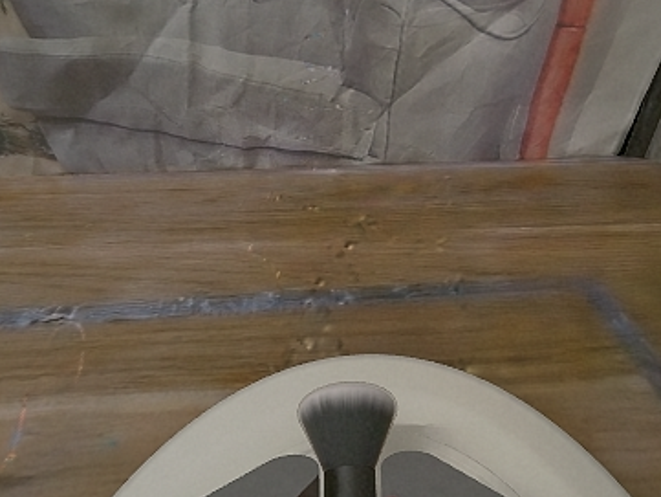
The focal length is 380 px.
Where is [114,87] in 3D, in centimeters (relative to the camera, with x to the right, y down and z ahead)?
(-26.0, -20.4, 49.6)

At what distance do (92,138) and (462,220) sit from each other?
19.12 inches

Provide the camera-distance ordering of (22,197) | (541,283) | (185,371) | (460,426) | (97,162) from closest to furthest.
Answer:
(460,426), (185,371), (541,283), (22,197), (97,162)

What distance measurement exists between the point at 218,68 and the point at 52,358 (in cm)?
34.4

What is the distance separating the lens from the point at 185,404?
25.5cm

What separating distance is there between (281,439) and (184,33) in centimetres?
46.1

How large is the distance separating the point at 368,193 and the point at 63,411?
0.331 metres

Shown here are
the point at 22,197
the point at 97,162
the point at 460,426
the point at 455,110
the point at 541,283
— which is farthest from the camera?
the point at 97,162

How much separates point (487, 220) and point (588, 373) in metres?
0.187

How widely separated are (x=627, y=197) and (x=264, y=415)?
17.88 inches

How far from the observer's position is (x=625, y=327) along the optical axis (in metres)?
0.260

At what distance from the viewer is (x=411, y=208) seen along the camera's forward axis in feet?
1.375

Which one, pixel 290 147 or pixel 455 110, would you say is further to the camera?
pixel 290 147

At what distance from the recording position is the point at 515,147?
49.7 centimetres

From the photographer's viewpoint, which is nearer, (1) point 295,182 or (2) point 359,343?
(2) point 359,343

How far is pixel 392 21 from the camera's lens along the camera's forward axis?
1.343 feet

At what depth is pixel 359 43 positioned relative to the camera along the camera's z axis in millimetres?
429

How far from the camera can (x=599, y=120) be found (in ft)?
1.495

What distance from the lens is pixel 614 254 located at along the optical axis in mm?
325

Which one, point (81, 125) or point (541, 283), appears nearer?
point (541, 283)

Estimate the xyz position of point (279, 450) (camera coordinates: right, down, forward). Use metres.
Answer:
(-0.020, 0.089, 0.181)

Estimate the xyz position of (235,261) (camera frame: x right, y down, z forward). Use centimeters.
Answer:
(-8.2, 0.9, 36.9)

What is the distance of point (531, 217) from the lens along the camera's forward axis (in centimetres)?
38.4
